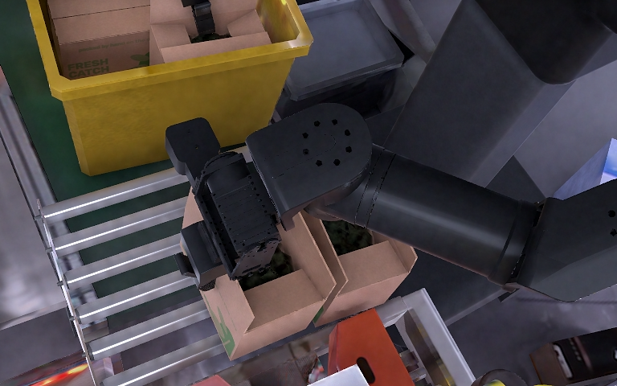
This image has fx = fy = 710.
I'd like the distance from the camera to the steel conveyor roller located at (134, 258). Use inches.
39.2
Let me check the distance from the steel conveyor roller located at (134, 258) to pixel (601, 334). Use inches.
44.5
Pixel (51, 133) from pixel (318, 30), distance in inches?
29.7
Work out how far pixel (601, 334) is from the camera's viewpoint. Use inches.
63.6
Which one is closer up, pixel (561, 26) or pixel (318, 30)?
pixel (561, 26)
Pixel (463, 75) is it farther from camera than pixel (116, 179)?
No
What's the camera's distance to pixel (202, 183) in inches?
27.5
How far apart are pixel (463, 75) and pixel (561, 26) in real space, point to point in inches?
8.7
